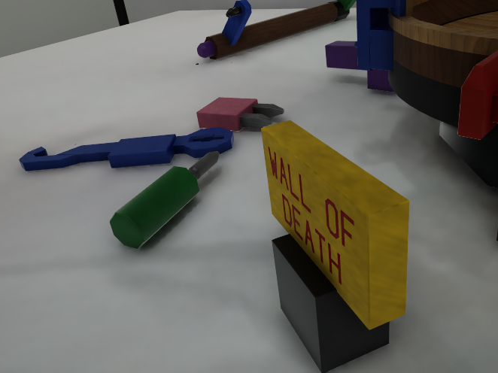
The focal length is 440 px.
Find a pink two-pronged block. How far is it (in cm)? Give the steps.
Position in the image: (237, 115)
Edge pixels: (196, 112), (275, 116)
Size in pixels = √((275 − 196)² + (116 − 112)²) = 79 px
Actual size ≈ 5.2 cm
Depth = focal length × actual size / size in pixels = 440 × 5.2 / 79 = 29.0 cm
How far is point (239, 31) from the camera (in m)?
0.451
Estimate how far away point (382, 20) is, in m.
0.203
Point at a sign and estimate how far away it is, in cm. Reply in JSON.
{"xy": [337, 282], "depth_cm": 10.7}
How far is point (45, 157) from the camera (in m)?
0.270
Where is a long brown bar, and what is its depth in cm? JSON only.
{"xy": [302, 19], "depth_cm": 52.5}
